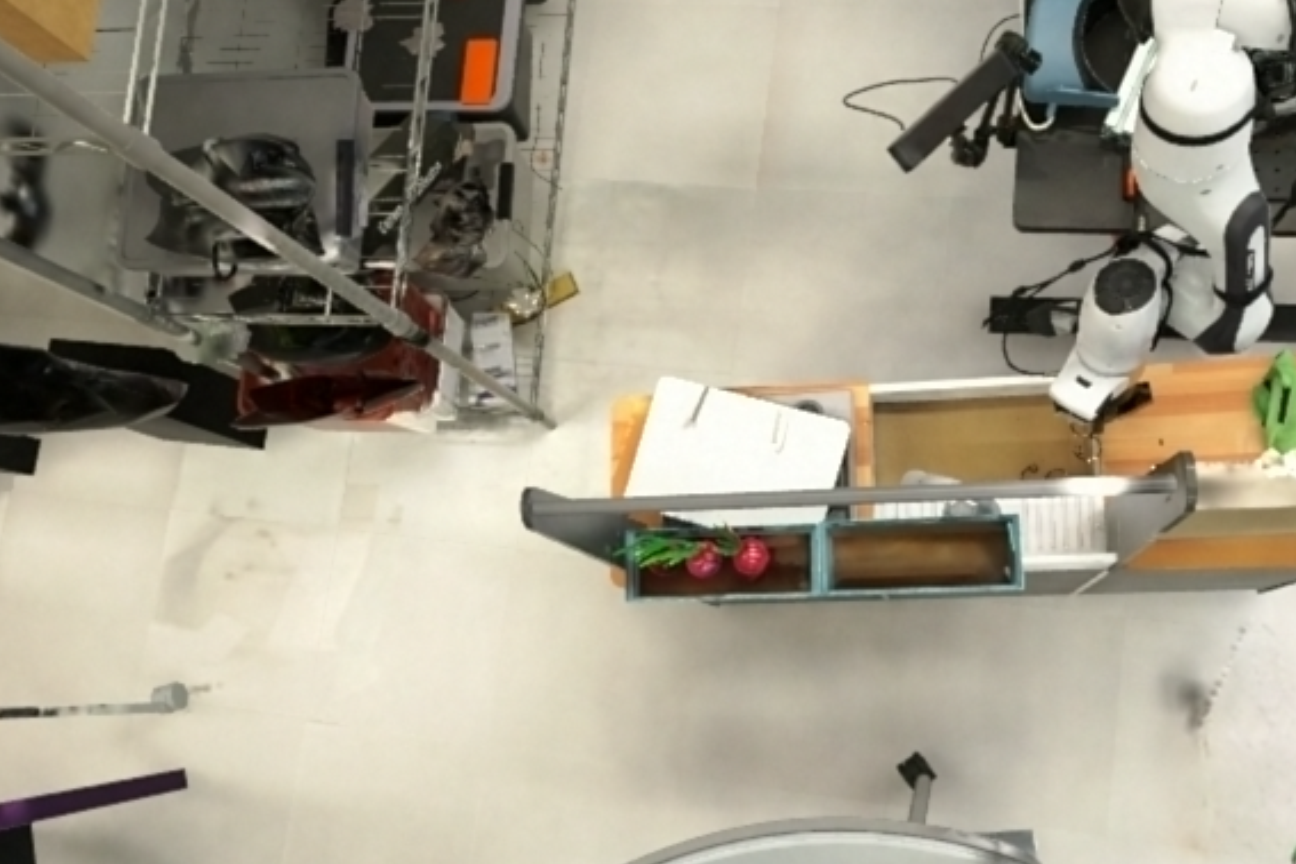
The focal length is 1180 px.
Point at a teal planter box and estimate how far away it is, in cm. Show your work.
Pixel: (942, 540)
Endpoints: (818, 559), (1021, 551)
Span in the image = sqrt((1021 - 818)**2 + (559 - 551)**2) = 203 px
Actual span ~ 26.2 cm
Depth = focal length * actual span / span in the image = 1180 * 26.2 / 203 = 152.3 cm
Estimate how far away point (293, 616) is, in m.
2.478
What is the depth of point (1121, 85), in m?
1.536
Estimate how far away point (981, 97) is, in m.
1.318
